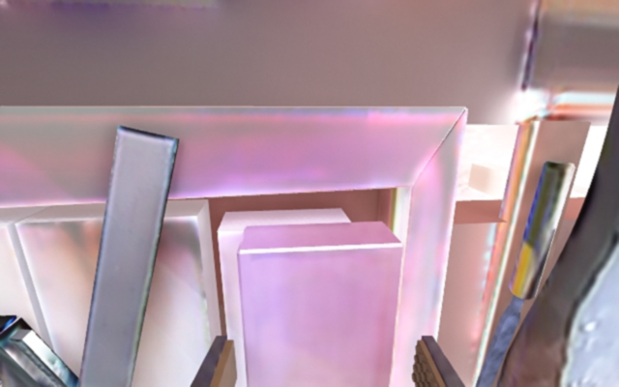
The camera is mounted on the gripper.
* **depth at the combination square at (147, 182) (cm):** 12.2
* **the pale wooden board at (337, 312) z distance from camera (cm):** 12.5
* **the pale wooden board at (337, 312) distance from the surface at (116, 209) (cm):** 10.5
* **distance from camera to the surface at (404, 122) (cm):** 13.0
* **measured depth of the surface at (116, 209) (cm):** 12.3
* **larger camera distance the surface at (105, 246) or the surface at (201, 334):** surface at (201, 334)
